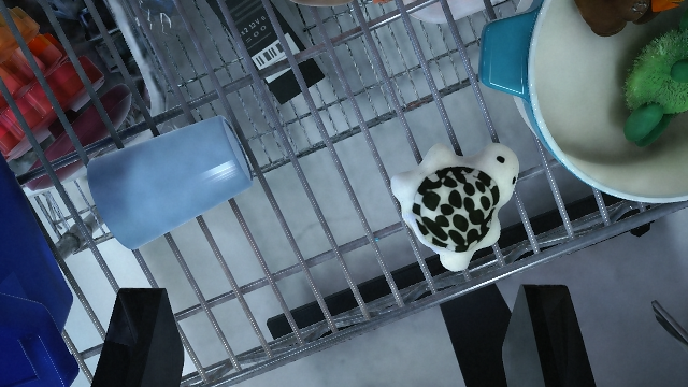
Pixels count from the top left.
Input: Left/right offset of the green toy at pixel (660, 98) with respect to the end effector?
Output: 6 in right.
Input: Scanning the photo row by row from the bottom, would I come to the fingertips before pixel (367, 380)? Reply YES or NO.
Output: NO.
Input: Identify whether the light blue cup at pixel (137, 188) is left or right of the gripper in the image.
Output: Left.
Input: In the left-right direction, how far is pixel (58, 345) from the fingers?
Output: 5 in left.
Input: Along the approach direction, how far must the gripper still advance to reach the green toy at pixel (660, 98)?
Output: 8 in.
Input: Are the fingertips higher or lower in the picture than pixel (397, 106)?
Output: Lower.
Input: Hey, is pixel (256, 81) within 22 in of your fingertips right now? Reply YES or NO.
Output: YES.
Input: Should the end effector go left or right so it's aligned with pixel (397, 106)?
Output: Right.
